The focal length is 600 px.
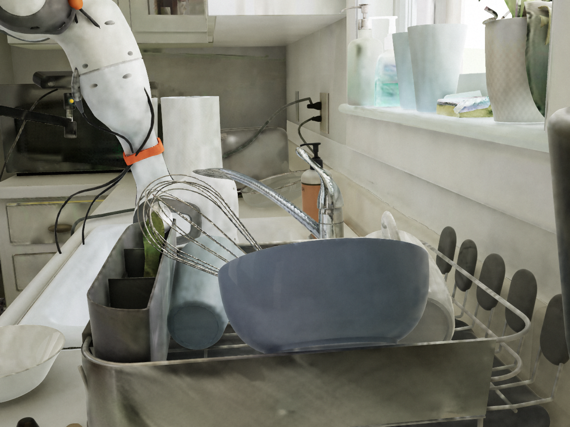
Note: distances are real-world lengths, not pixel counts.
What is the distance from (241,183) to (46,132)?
86.7cm

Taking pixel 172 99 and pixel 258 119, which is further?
pixel 258 119

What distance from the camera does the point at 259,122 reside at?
2.595 meters

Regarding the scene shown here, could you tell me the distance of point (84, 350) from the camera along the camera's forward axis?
0.439m

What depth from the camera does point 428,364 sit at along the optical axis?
440 millimetres

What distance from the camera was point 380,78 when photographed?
1.144m

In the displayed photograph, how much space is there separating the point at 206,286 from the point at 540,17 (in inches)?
16.65

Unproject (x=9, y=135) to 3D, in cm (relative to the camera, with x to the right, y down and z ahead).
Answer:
(-96.9, -27.5, 209.8)

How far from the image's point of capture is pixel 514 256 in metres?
0.670

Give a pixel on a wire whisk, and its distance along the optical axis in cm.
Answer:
(190,263), 53.9 cm

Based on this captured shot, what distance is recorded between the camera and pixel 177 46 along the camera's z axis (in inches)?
94.94

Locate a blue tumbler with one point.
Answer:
(443, 62)

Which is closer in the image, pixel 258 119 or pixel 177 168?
pixel 177 168

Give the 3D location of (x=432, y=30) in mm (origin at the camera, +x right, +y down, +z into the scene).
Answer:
(214, -266, 867)

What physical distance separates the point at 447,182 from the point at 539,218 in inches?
9.14

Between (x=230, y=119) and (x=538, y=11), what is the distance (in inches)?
80.82

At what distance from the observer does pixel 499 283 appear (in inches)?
23.09

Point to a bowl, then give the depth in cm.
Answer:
(380, 276), 40.5 cm

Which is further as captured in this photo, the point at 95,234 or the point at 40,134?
the point at 40,134

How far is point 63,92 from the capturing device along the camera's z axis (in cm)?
209.0
